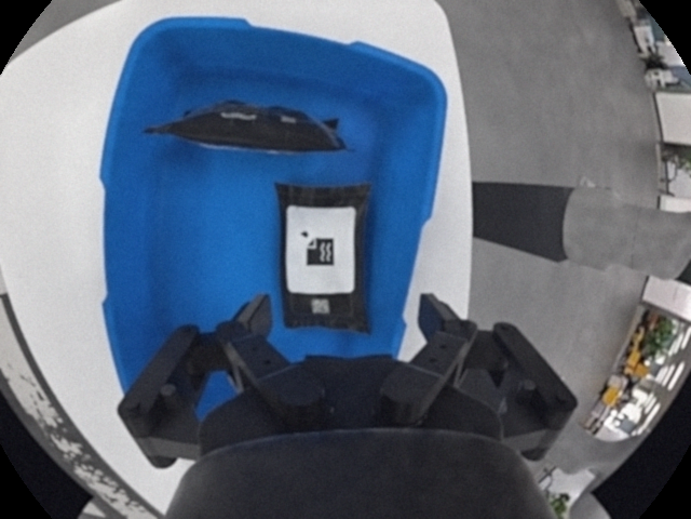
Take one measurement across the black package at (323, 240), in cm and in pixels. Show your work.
Physical span ≈ 12.9 cm
Edges: (323, 185), (323, 327)
Apparent span = 327 − 185 = 142 px
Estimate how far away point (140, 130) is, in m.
0.142
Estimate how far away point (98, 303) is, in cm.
19.4
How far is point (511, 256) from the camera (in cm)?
153.2
